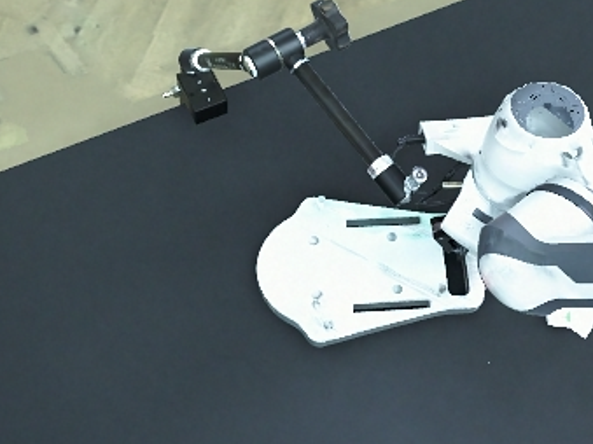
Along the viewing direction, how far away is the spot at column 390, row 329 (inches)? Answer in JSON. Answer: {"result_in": 42.4}
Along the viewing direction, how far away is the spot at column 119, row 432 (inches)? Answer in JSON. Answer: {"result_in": 40.1}
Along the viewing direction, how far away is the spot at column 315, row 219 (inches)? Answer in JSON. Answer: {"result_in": 43.5}
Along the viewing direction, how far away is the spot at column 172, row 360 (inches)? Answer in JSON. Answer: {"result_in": 41.4}
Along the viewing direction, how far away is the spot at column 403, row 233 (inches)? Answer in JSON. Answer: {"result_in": 43.2}
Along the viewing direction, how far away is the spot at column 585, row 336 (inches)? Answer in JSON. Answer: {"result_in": 42.7}
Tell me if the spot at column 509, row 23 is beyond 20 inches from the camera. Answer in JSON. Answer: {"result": true}
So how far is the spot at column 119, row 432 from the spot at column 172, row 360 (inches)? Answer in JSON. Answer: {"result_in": 3.8}
